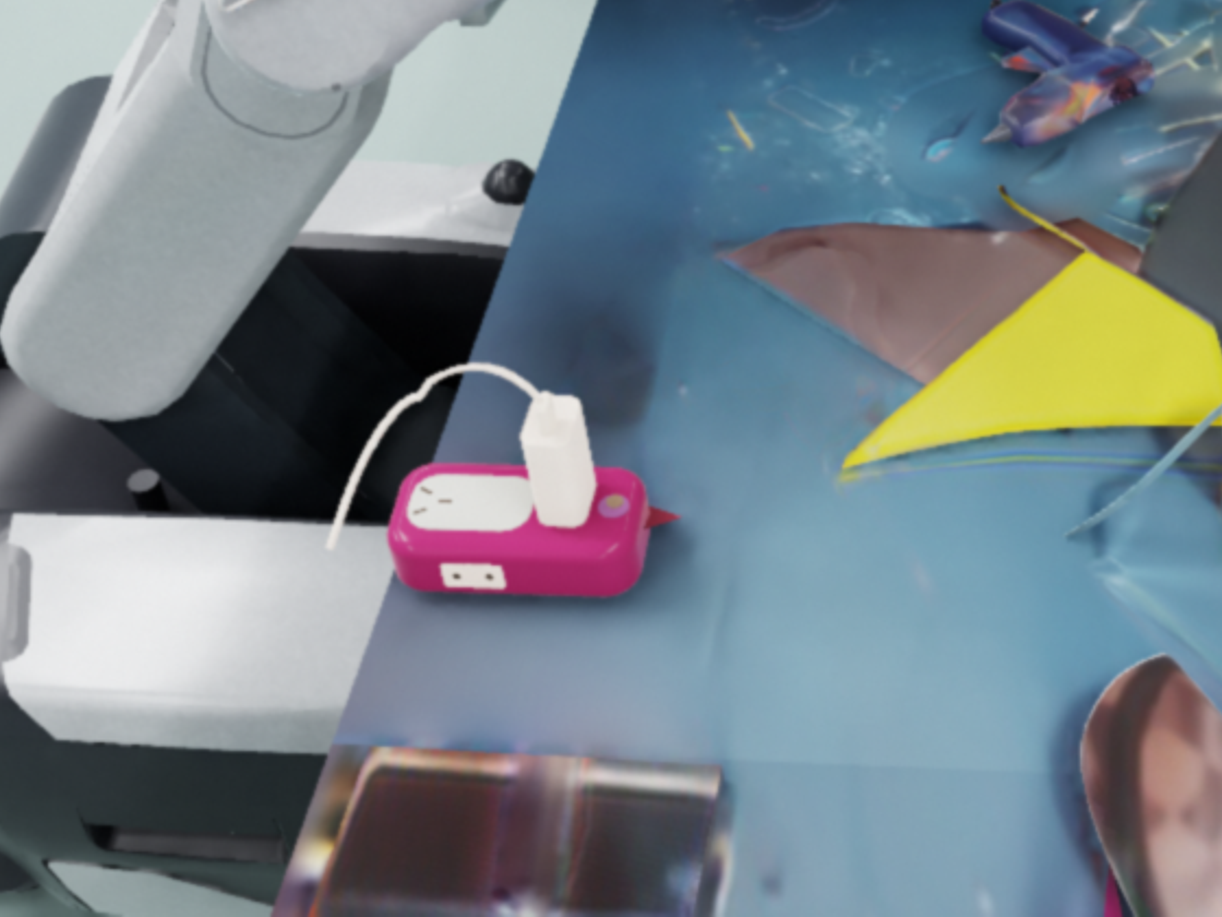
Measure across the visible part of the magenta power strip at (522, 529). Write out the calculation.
Actual size ≈ 12.5 cm
Edges: (388, 525), (649, 533)
Size in the image = √((649 − 388)² + (533 − 525)²) = 261 px
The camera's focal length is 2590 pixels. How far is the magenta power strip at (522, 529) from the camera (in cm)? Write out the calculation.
Depth = focal length × actual size / size in the image = 2590 × 12.5 / 261 = 124.0 cm
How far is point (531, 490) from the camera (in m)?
1.242
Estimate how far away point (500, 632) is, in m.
1.226
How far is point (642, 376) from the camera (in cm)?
134.5
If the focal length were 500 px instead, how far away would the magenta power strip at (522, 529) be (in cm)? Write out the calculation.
Depth = focal length × actual size / size in the image = 500 × 12.5 / 261 = 23.9 cm
